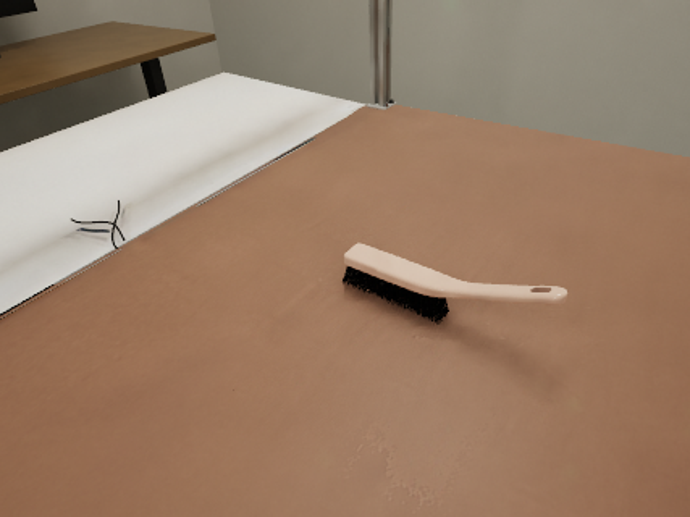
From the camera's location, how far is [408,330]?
608 millimetres

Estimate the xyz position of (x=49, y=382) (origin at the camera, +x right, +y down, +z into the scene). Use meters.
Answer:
(-0.341, 0.142, 0.563)

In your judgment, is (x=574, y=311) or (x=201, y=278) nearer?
(x=574, y=311)

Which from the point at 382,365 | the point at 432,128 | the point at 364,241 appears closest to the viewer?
the point at 382,365

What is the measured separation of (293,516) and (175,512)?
0.347ft

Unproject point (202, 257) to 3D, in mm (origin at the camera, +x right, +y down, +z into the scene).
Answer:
(-218, -1, 752)

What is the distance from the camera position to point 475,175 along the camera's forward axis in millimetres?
933

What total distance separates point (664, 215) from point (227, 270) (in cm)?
69.3

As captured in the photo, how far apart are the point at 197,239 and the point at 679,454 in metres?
0.674

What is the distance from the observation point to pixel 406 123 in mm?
1160

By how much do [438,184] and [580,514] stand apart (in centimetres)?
60.2

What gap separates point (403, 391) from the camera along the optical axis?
53.3 centimetres

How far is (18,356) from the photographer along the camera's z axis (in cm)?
59.8

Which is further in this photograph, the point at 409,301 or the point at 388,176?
the point at 388,176

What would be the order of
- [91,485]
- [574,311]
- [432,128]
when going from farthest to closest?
[432,128]
[574,311]
[91,485]

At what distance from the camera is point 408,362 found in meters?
0.566

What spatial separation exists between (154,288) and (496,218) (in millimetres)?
540

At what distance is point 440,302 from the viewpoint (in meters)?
0.612

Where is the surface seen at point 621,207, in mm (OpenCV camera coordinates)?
(455, -84, 818)

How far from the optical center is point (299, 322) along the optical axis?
0.627 m

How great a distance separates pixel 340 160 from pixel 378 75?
1.087 feet

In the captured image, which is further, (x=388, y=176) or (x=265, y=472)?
(x=388, y=176)

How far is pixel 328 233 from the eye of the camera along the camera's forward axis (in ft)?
2.598
